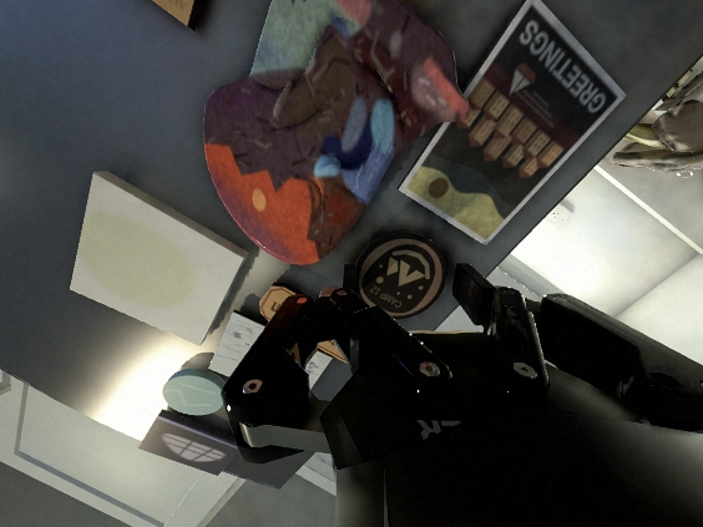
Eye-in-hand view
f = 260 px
Operator: Which of the spot at pixel x=115, y=0 and the spot at pixel x=13, y=135 is closer to the fingertips?
Robot: spot at pixel x=115, y=0
